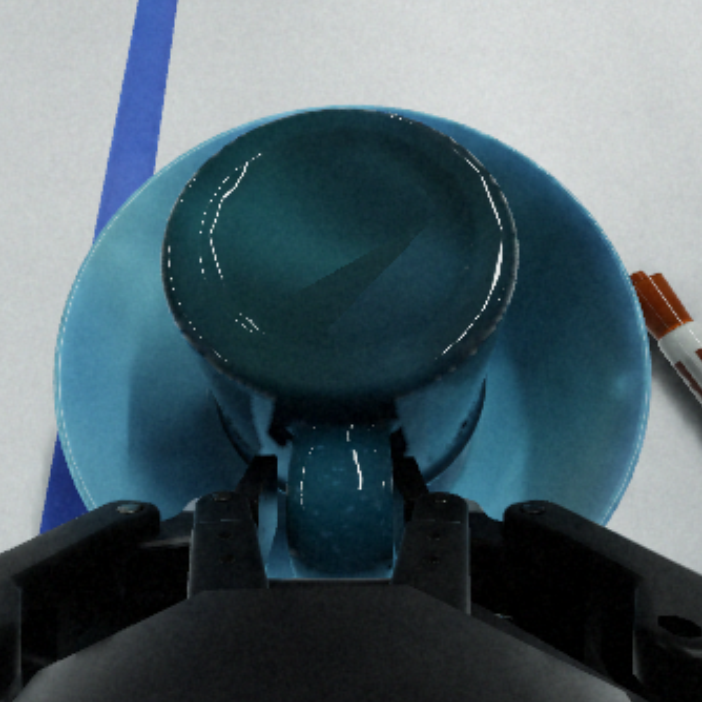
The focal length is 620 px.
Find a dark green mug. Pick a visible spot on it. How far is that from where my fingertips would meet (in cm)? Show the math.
Where the fingertips would meet: pixel (334, 491), depth ≈ 18.2 cm
Dark green mug: pixel (381, 301), depth ≈ 15.2 cm
Ahead = object depth - fingertip depth = 15.2 - 18.2 = -3.0 cm
Right of the fingertips ≈ 1.2 cm
Down from the fingertips ≈ -5.6 cm
Straight-line distance = √(ahead² + right² + down²) = √((-3.0)² + 1.2² + (-5.6)²) = 6.5 cm
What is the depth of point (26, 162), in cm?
30.4
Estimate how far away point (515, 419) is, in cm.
22.2
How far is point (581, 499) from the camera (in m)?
0.168
